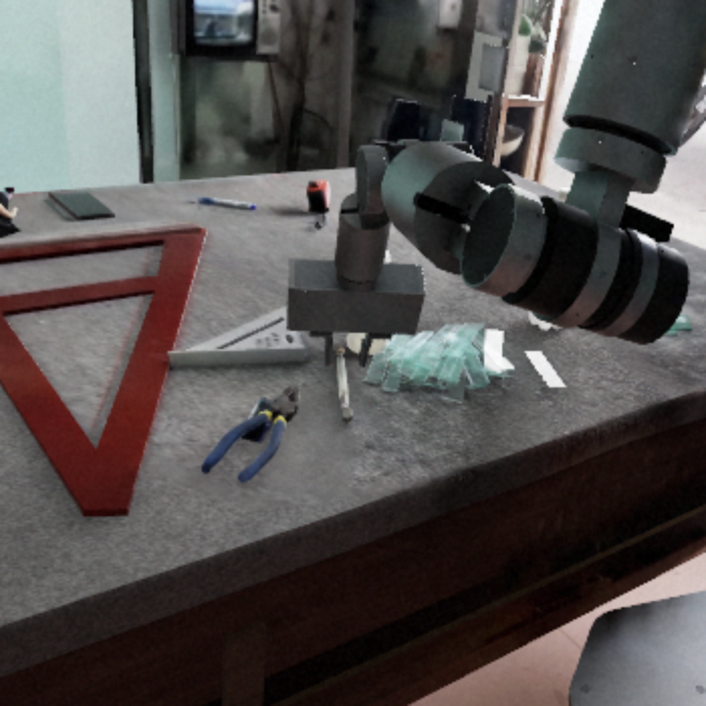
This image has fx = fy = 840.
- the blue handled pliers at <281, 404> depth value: 988 mm.
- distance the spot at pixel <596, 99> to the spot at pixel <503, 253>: 120 mm.
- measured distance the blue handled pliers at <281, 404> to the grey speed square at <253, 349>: 141 mm.
